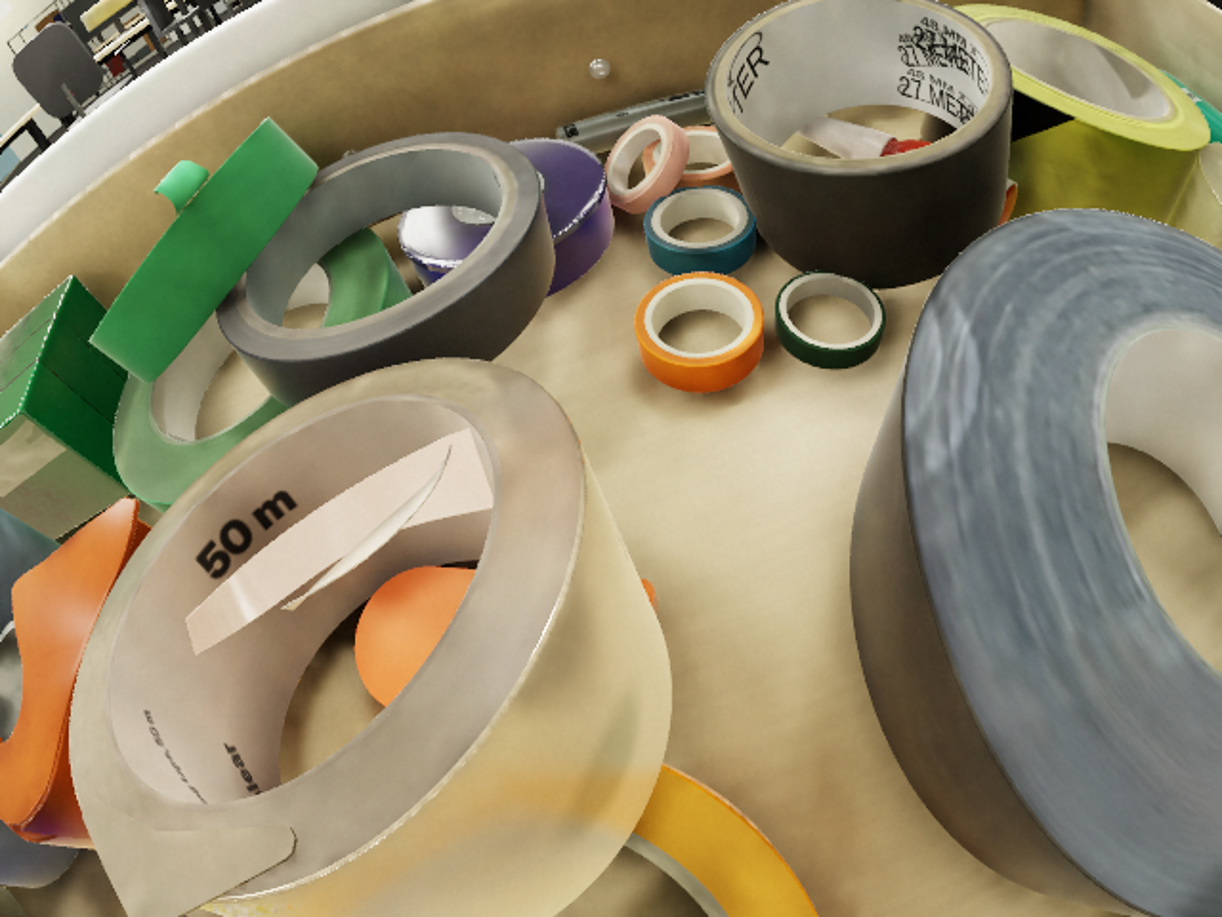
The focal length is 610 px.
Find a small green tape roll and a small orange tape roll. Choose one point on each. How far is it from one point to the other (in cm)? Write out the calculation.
Small green tape roll: pixel (823, 281), depth ≈ 16.2 cm
Small orange tape roll: pixel (726, 363), depth ≈ 14.7 cm
Gap across the image ≈ 4.2 cm
Depth gap = 16.2 - 14.7 = 1.5 cm
Total distance = √(gap across the image² + depth gap²) = √(4.2² + 1.5²) = 4.5 cm
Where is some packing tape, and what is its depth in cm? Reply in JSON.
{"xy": [241, 595], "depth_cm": 8.4}
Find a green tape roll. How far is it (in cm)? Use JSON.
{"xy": [270, 186], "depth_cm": 13.6}
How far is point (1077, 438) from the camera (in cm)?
8.1
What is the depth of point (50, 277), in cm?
17.5
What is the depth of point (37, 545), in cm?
13.9
